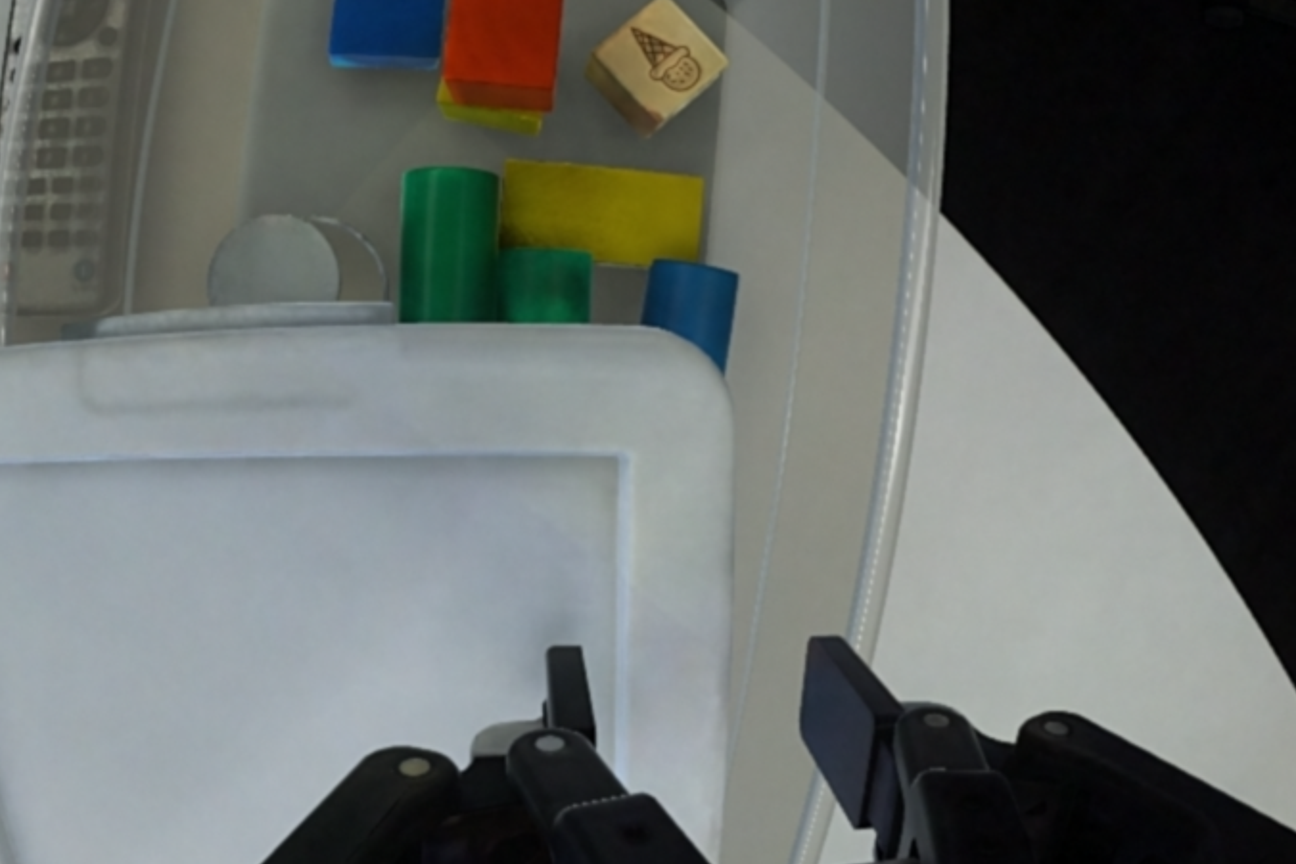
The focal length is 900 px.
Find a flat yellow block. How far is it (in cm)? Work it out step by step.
Pixel: (637, 211)
Endpoints: (500, 207), (701, 224)
Apparent size = √((701 - 500)² + (224 - 207)²) = 202 px
Actual size ≈ 6.1 cm
Depth = focal length · actual size / apparent size = 900 · 6.1 / 202 = 27.2 cm
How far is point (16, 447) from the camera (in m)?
0.166
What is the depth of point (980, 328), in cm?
28.9
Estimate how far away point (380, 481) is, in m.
0.174
